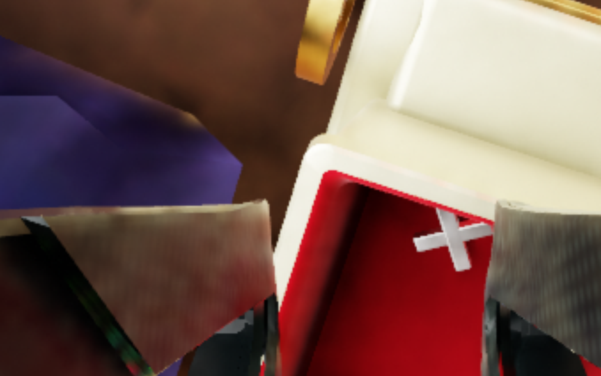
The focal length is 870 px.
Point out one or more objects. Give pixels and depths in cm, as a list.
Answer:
- small cross pendant (447, 233): 15.1 cm

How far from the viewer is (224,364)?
84 mm

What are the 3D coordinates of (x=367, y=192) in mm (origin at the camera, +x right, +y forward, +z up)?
(12, 152, -1)

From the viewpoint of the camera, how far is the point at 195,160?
154mm

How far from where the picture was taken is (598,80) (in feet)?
0.443

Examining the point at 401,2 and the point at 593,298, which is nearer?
the point at 593,298

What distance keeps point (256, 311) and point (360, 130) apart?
0.044 m

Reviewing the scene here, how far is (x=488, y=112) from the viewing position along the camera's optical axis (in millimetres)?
141

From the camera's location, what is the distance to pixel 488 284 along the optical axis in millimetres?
84

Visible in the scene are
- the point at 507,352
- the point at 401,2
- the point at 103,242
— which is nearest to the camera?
the point at 103,242

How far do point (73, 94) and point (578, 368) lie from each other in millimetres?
99

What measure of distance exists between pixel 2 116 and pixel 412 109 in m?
0.068

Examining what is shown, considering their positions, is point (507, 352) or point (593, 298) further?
point (507, 352)

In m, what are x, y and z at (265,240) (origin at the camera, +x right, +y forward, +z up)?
(-0.003, 0.083, -0.005)

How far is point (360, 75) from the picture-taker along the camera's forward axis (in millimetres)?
147

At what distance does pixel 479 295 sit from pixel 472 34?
50 mm

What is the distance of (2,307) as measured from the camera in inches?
1.33

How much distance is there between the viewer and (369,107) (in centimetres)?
14.3
